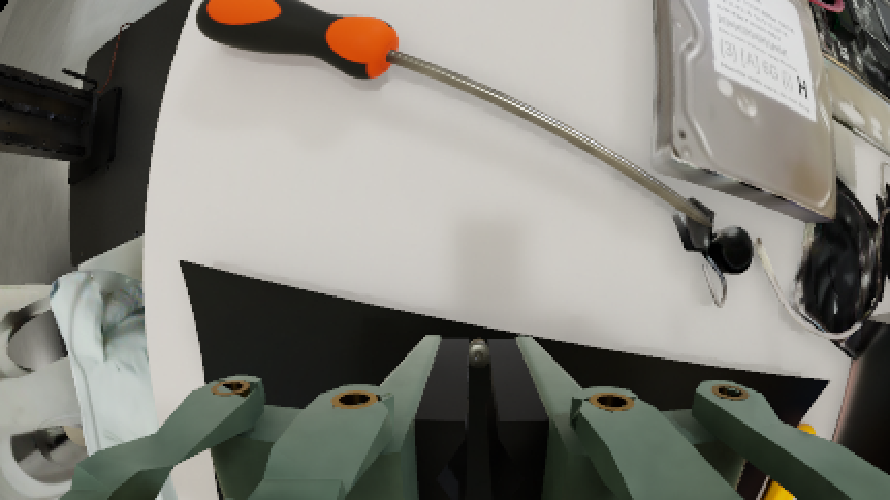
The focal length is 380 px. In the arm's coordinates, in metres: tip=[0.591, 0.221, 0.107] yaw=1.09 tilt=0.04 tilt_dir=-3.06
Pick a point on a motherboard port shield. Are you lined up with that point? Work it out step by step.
Motherboard port shield: at (849, 114)
Going straight down, the gripper lands at: (479, 350)
Gap right in the picture ≈ 0.226 m
Gap up in the picture ≈ 0.133 m
Picture right, in the arm's axes = (cos(yaw), sin(yaw)) = (cos(1.09), sin(1.09)) = (0.462, 0.887)
Picture up, in the arm's axes = (-sin(yaw), cos(yaw)) = (-0.887, 0.462)
Move = gap right * picture right + gap up * picture up = 0.226 * (0.462, 0.887) + 0.133 * (-0.887, 0.462) = (-0.014, 0.262) m
New position = tip + move = (0.591, 0.221) + (-0.014, 0.262) = (0.577, 0.483) m
Length of the move = sqrt((-0.014)^2 + 0.262^2) = 0.262 m
Lined up (within 0.02 m)? 0.262 >= 0.02, so no
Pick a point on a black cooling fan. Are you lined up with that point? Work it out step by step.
Black cooling fan: at (837, 302)
Going straight down, the gripper lands at: (479, 350)
Gap right in the picture ≈ 0.199 m
Gap up in the picture ≈ 0.017 m
Picture right, in the arm's axes = (cos(yaw), sin(yaw)) = (cos(1.09), sin(1.09)) = (0.462, 0.887)
Picture up, in the arm's axes = (-sin(yaw), cos(yaw)) = (-0.887, 0.462)
Move = gap right * picture right + gap up * picture up = 0.199 * (0.462, 0.887) + 0.017 * (-0.887, 0.462) = (0.077, 0.184) m
New position = tip + move = (0.591, 0.221) + (0.077, 0.184) = (0.668, 0.405) m
Length of the move = sqrt(0.077^2 + 0.184^2) = 0.199 m
Lined up (within 0.02 m)? 0.199 >= 0.02, so no
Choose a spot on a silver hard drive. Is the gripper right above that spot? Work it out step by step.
Silver hard drive: at (727, 127)
Going straight down, the gripper lands at: (479, 350)
Gap right in the picture ≈ 0.101 m
Gap up in the picture ≈ 0.090 m
Picture right, in the arm's axes = (cos(yaw), sin(yaw)) = (cos(1.09), sin(1.09)) = (0.462, 0.887)
Picture up, in the arm's axes = (-sin(yaw), cos(yaw)) = (-0.887, 0.462)
Move = gap right * picture right + gap up * picture up = 0.101 * (0.462, 0.887) + 0.090 * (-0.887, 0.462) = (-0.033, 0.131) m
New position = tip + move = (0.591, 0.221) + (-0.033, 0.131) = (0.558, 0.352) m
Length of the move = sqrt((-0.033)^2 + 0.131^2) = 0.135 m
Lined up (within 0.02 m)? 0.135 >= 0.02, so no
